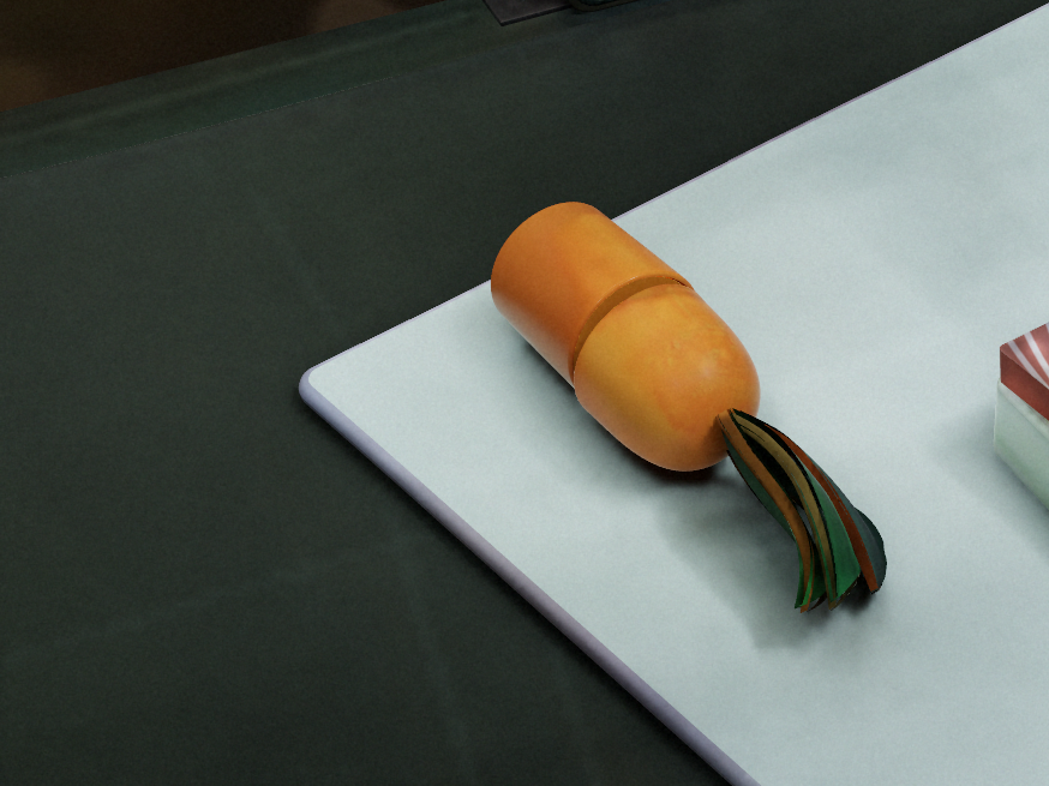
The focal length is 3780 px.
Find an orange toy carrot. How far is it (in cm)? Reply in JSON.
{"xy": [653, 406], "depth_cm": 89.3}
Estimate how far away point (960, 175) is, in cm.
100.7
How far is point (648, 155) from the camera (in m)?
1.027
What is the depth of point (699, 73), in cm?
105.6
